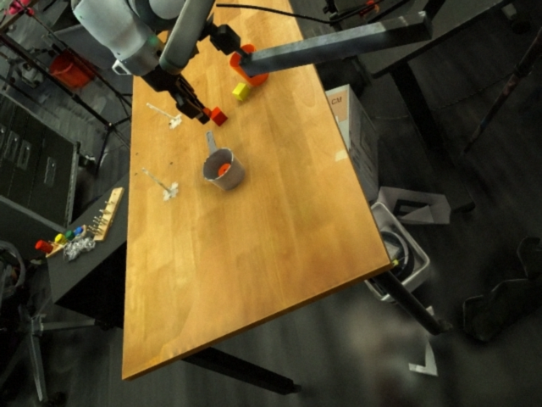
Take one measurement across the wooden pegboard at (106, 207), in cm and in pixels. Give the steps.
Physical size ≈ 21.7 cm
Endpoints: (94, 240), (114, 189)
Apparent size = √((114 − 94)² + (240 − 189)²) = 55 px
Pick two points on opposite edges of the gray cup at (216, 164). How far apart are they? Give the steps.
Physical size ≈ 8.6 cm
Endpoints: (204, 177), (231, 150)
Apparent size = √((231 − 204)² + (177 − 150)²) = 38 px
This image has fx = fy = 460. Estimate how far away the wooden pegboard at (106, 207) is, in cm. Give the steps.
Distance = focal length × physical size / apparent size = 460 × 21.7 / 55 = 181.5 cm
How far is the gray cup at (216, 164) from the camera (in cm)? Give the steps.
Distance = focal length × physical size / apparent size = 460 × 8.6 / 38 = 104.1 cm
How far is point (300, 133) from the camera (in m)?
1.02
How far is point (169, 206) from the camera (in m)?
1.15
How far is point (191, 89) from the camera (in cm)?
101.4
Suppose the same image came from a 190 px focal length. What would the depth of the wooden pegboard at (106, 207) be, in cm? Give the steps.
Distance = focal length × physical size / apparent size = 190 × 21.7 / 55 = 75.0 cm
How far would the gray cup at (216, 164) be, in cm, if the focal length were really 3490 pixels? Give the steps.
Distance = focal length × physical size / apparent size = 3490 × 8.6 / 38 = 789.8 cm
